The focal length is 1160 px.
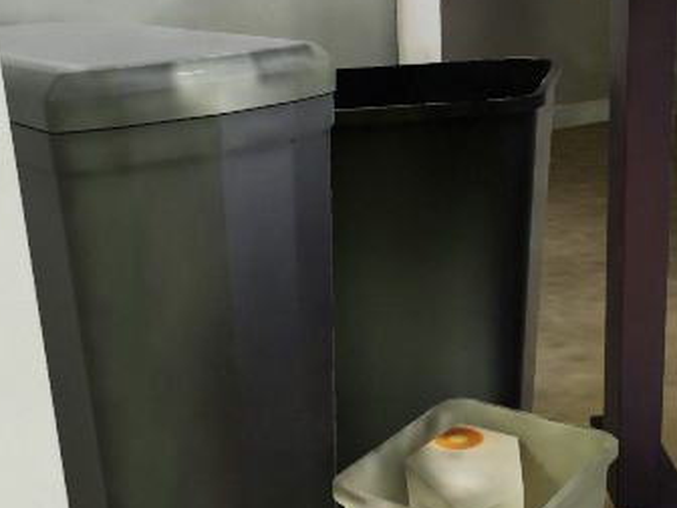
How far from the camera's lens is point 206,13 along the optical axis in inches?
51.47

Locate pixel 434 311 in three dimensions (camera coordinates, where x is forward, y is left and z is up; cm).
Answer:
(110.4, -9.2, -5.5)

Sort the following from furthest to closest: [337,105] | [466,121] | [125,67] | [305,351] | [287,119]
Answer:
[337,105] → [466,121] → [305,351] → [287,119] → [125,67]

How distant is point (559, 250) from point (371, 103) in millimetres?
1269

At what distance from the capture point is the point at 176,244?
84.4cm

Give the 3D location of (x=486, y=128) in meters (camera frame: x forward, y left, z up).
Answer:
(1.053, -0.134, 0.114)

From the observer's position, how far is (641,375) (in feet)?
3.775

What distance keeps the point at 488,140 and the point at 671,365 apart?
92.6 centimetres

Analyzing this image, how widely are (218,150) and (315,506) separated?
336 mm

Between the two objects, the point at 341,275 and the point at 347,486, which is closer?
the point at 347,486

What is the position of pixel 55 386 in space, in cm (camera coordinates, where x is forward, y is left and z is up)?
(91.8, 22.3, -10.4)

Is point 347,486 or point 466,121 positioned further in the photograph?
point 466,121

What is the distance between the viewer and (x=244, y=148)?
853mm

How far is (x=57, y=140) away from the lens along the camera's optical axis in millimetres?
789

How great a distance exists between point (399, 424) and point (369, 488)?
6.72 inches

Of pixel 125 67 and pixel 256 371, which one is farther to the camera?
pixel 256 371

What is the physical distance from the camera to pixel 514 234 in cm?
109.4

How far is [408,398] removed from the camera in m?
1.130

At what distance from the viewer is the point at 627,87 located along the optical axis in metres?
1.069

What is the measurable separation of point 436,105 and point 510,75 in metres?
0.315

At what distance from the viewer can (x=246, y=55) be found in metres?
0.847

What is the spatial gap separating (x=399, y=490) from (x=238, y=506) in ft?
0.515

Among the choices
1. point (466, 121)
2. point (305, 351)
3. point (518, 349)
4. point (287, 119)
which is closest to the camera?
point (287, 119)
